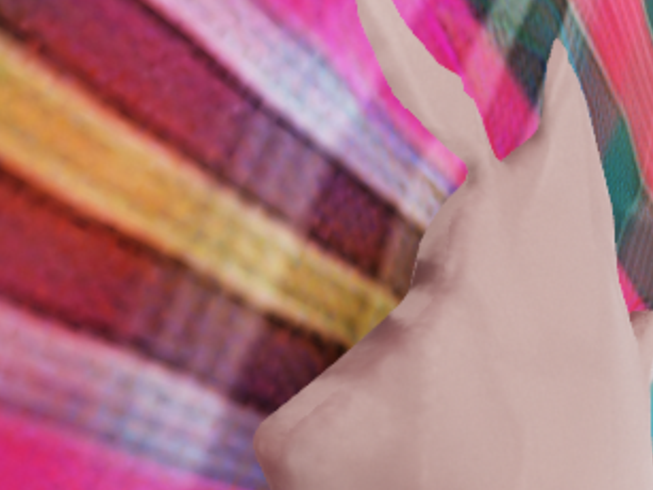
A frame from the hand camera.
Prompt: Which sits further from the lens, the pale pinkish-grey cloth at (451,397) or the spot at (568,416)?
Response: the spot at (568,416)

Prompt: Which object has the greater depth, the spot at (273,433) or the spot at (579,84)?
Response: the spot at (579,84)

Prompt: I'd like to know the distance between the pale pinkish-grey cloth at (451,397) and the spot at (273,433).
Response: 3.2 cm

